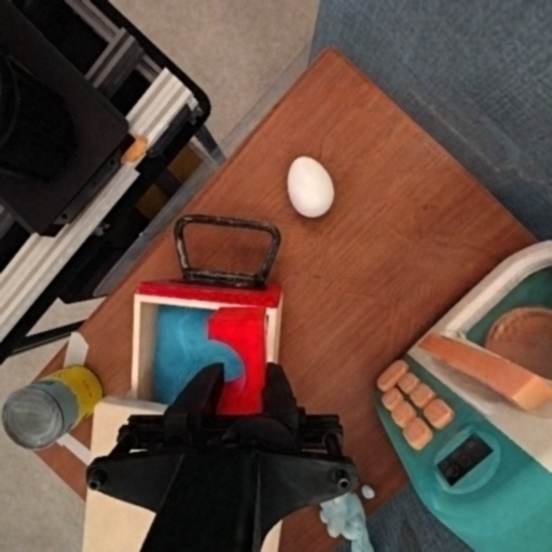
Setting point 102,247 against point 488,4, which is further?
point 102,247

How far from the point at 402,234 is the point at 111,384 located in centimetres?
37.3

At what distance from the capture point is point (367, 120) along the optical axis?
0.247 meters

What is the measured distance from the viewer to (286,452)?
89 mm

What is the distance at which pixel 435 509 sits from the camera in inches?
5.42

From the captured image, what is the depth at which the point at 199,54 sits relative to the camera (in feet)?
2.926

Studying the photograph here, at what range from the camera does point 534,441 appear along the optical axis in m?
0.122

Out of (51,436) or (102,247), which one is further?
(102,247)

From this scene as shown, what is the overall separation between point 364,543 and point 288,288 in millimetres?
267

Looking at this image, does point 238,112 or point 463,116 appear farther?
point 238,112

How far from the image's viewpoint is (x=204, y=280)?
0.217 metres

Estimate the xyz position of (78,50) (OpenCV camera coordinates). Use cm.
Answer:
(-24.3, -27.8, 29.4)

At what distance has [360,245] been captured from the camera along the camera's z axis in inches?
10.05

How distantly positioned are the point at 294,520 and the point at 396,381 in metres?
0.213

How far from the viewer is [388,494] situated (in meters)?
0.271

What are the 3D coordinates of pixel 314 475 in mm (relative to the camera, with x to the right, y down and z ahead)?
(14, 74, 89)

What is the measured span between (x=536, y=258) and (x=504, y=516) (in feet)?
0.643
